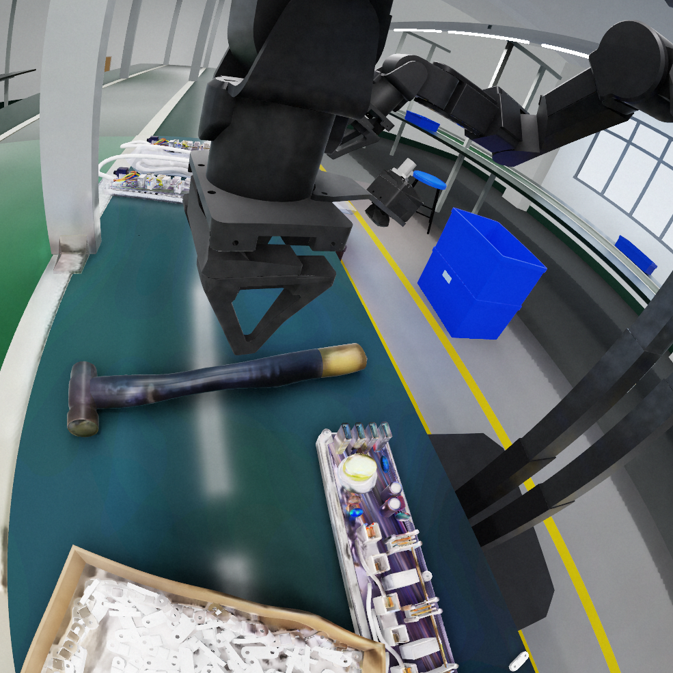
From the camera's viewpoint, is the surface at (565, 119) closer in than the surface at (67, 381)? Return a boolean.
false
I want to know how far the long narrow electronic strip @ (385, 598) is from the camera. Answer in mm.
182
If I'm looking through this camera, how far away is the power strip @ (126, 186), in mm?
484
How far away does the shallow open-top box @ (51, 615) sit from the point where this was shot, in mm?
104
From the camera's point of view, is the hammer @ (341, 362) or the surface at (381, 49) farther away?
hammer @ (341, 362)
Find the depth of the surface at (404, 89). Answer in mm.
419
Determine whether the surface at (436, 475) is positioned farther from the camera than the surface at (563, 565). Return a boolean.
false
Give me the range from the camera to the surface at (346, 194). Answer in mm.
180
